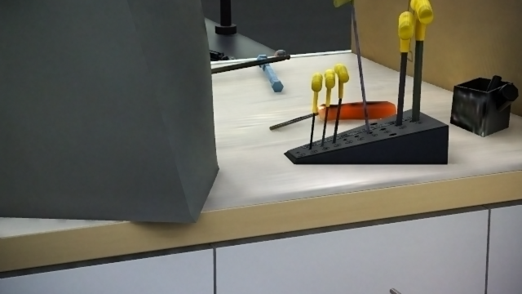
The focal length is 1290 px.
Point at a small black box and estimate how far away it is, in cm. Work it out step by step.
Location: (480, 115)
Endpoints: (453, 94), (509, 112)
Span in the image = √((509 − 453)² + (112 − 94)²) = 59 px
True span ≈ 8.7 cm
Depth = focal length × true span ÷ span in the image = 1290 × 8.7 ÷ 59 = 190.2 cm
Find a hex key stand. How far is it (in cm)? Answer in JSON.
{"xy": [361, 145], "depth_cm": 169.9}
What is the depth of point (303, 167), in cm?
168.7
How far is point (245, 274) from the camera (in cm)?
155.7
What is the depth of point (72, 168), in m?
1.473
